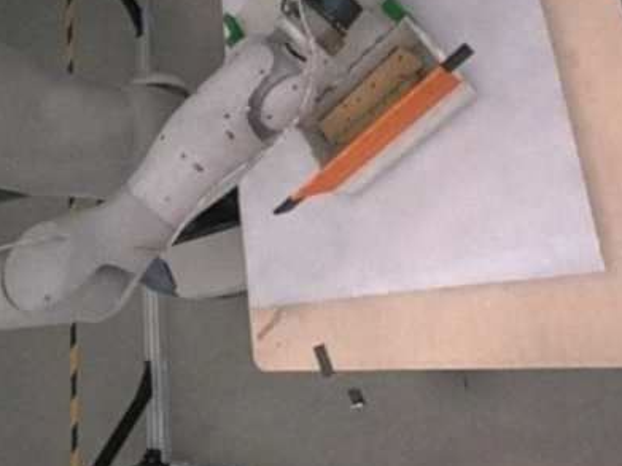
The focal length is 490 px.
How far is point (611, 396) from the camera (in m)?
1.033
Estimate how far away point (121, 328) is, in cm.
200.8
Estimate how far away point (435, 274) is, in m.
0.627
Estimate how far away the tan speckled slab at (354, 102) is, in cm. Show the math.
Physical span ≈ 16.2 cm
Edge pixels: (323, 132), (411, 52)
Span in the image = √((411 - 323)² + (132 - 52)²) = 119 px
Distance from the camera = focal length · physical span / span in the image = 490 · 16.2 / 119 = 66.7 cm
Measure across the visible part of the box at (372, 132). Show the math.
Physical span ≈ 13.3 cm
Edge pixels: (332, 86), (397, 159)
Span in the image = √((397 - 332)² + (159 - 86)²) = 98 px
